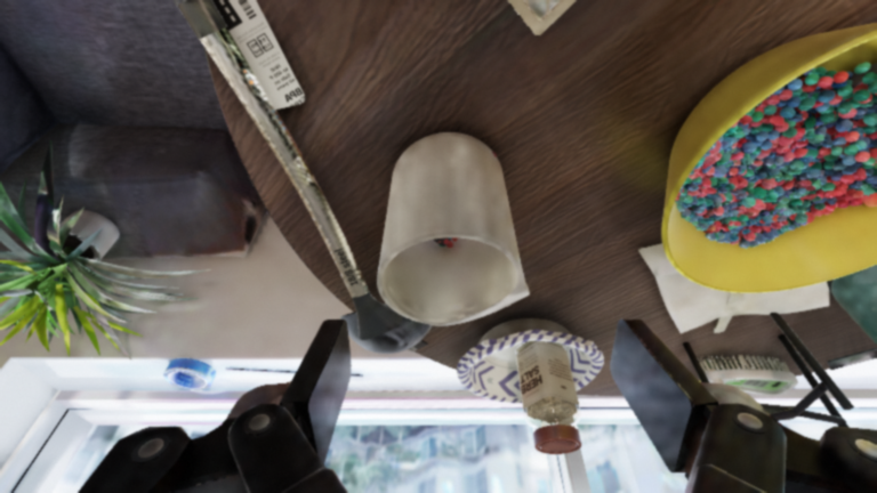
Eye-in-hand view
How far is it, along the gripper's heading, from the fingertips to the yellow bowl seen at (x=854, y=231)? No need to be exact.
about 5 inches

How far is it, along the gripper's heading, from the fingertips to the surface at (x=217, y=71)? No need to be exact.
about 5 inches

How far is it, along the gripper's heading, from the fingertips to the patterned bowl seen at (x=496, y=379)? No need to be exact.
about 10 inches

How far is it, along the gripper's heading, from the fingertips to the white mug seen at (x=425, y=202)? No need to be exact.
about 3 inches

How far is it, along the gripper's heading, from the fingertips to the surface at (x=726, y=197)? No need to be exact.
about 6 inches

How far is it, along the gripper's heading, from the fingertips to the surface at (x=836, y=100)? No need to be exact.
about 5 inches

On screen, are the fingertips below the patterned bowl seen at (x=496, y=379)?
no

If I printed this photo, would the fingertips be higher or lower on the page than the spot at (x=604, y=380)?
higher

